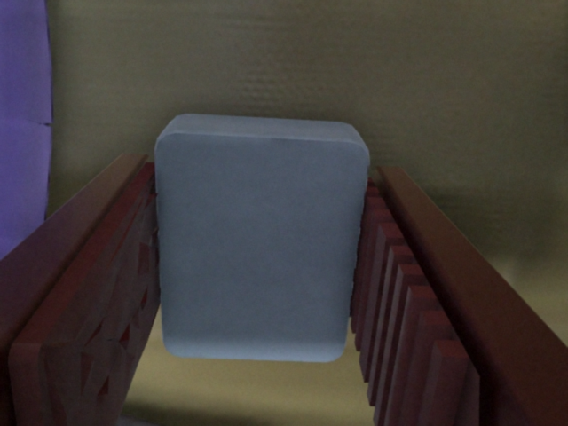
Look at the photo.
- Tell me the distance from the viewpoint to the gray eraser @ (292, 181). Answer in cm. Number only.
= 6.7
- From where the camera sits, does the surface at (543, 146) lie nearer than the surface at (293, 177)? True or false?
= False.
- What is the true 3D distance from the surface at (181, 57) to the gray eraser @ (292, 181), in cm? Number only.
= 3.4
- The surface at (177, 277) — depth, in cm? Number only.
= 7.2
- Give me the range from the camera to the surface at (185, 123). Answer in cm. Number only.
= 6.8
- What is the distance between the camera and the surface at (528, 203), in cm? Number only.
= 9.7
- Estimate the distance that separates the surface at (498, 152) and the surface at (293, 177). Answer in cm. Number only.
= 4.6
